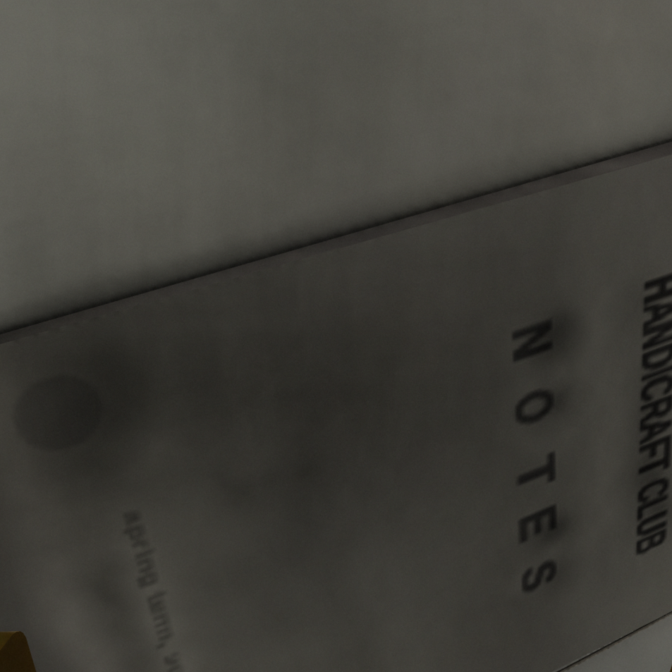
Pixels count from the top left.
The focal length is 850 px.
Point (184, 92) sits 0.177m from the camera.
In this image, the depth of point (222, 646) is roughly 0.224m.
Point (333, 30) is at a depth of 0.186m.
The camera sees point (196, 463) at a depth of 0.200m.
Judging by eye, point (387, 84) is 0.196m from the camera.
Along the camera's viewing axis, point (456, 173) is 0.213m out.
